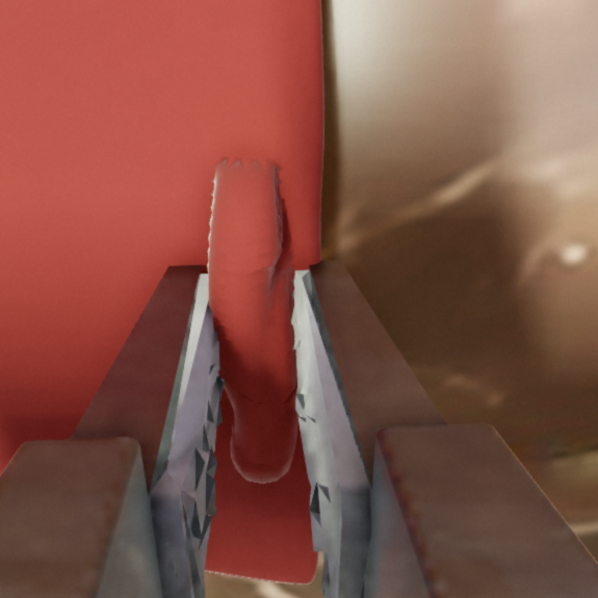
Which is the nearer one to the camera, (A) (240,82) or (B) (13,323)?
(A) (240,82)

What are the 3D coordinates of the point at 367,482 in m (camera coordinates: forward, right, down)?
(0.036, 0.004, 0.012)

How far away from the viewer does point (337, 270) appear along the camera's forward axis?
0.220ft

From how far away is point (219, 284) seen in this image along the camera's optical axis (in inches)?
2.29

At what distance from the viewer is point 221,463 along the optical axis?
0.281ft

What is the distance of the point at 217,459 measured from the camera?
8.5 cm

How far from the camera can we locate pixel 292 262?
0.220ft

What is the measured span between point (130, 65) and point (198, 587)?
0.189 ft

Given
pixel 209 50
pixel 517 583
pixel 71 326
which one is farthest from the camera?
pixel 71 326

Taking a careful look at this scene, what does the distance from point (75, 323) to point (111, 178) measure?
0.085 feet

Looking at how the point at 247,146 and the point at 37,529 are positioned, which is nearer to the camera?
the point at 37,529

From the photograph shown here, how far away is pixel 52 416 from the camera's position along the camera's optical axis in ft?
0.299

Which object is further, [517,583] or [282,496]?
[282,496]

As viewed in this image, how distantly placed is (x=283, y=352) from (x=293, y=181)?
0.021 metres

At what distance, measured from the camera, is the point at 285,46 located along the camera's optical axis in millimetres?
60

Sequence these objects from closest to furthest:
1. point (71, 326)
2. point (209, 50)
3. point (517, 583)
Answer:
point (517, 583)
point (209, 50)
point (71, 326)

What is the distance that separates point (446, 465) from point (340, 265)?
0.041 m

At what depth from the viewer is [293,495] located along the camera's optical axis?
89 mm

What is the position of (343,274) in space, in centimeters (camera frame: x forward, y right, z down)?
(6.6, 0.6, -0.3)

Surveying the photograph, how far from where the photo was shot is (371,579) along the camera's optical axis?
0.118 ft

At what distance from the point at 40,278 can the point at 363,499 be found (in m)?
0.064

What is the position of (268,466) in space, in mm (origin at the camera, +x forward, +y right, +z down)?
(67, -4, 21)

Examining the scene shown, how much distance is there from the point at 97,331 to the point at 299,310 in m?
0.037
